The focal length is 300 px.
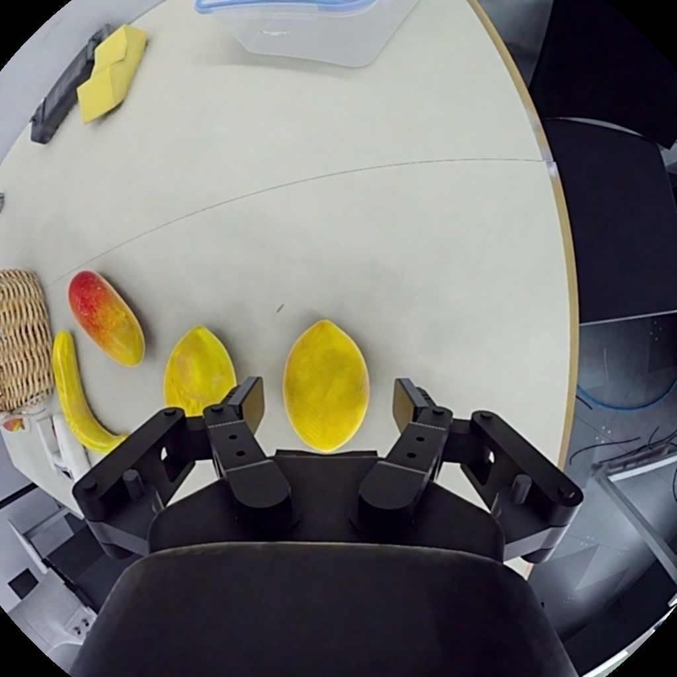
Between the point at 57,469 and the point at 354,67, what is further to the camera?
the point at 57,469

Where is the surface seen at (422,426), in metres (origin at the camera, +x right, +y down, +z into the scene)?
(0.026, 0.027, 0.087)

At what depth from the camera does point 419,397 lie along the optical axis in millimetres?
123

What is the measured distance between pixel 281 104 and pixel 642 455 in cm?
173.0

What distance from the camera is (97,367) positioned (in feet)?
0.806

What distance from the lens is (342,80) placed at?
15.9 centimetres

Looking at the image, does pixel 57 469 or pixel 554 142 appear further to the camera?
pixel 554 142

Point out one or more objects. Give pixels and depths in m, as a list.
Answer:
- yellow block (104, 100): 0.177 m
- yellow lemon (310, 385): 0.146 m
- wicker basket (14, 278): 0.215 m
- yellow banana (92, 432): 0.236 m
- red yellow mango (122, 344): 0.186 m

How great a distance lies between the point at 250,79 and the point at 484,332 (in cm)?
26.5

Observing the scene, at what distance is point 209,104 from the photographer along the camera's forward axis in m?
0.179

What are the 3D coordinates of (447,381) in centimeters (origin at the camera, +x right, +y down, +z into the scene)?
(7.0, 2.8, 18.1)

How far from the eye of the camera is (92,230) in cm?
22.2

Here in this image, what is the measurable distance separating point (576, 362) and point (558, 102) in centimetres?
50.9

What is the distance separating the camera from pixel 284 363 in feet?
0.657

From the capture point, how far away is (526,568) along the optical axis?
0.191 m

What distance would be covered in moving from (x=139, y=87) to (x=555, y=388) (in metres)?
0.480

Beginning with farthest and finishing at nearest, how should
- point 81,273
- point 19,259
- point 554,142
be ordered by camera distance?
point 554,142 > point 19,259 > point 81,273

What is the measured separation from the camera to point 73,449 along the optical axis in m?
0.256
